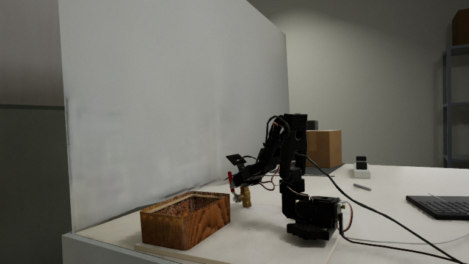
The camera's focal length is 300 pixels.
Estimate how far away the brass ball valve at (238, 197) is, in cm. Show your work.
Real span ~ 5.4 cm
Edge pixels: (232, 199), (250, 195)
Span in the image = sqrt((250 - 232)**2 + (199 - 195)**2) = 18 px
Depth = focal length * real span / span in the image = 300 * 5.4 / 18 = 90.0 cm
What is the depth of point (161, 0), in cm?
108.8
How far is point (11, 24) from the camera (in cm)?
167.9
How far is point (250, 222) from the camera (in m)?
0.760
